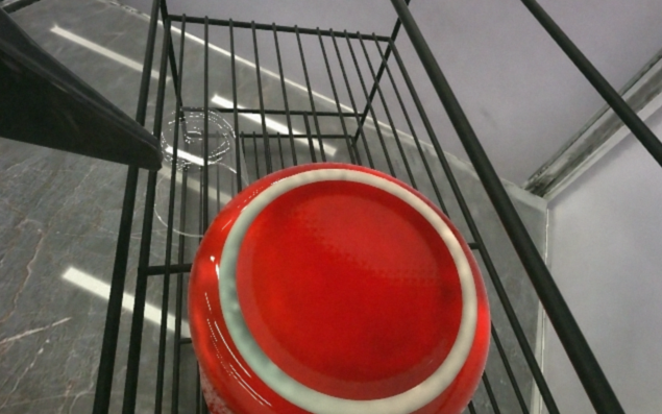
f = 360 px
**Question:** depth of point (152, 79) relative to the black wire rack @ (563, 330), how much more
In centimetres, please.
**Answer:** 36.3

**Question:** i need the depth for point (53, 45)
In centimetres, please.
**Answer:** 43.7

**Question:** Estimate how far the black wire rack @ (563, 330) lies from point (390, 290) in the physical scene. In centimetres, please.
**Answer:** 3.9

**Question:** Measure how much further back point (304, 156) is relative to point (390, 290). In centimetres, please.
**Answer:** 32.5

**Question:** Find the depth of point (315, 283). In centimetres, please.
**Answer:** 9.3

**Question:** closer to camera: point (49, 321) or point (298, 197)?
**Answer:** point (298, 197)

